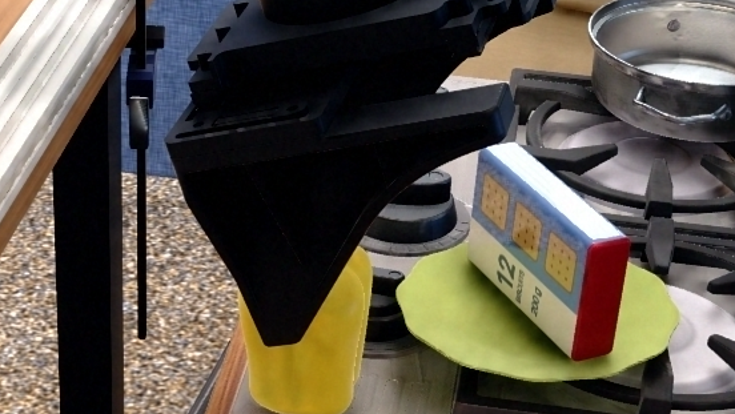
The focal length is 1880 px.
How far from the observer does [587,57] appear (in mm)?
1193

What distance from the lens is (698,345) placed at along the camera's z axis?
0.698 meters

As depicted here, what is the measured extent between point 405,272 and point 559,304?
0.109 m

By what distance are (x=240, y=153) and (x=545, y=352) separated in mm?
164

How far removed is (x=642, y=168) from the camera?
814 mm

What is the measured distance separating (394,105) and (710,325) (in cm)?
21.8

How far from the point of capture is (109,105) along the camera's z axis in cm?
110.4

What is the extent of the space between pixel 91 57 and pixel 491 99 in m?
0.424

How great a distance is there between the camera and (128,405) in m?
1.569

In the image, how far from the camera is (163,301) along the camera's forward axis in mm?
1711

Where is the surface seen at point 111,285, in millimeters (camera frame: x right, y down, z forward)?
(-159, 49, 1163)

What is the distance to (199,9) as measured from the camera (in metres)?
1.754

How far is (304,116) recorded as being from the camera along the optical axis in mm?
544

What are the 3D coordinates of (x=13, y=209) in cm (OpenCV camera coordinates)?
(-15.5, 0.1, 81.9)
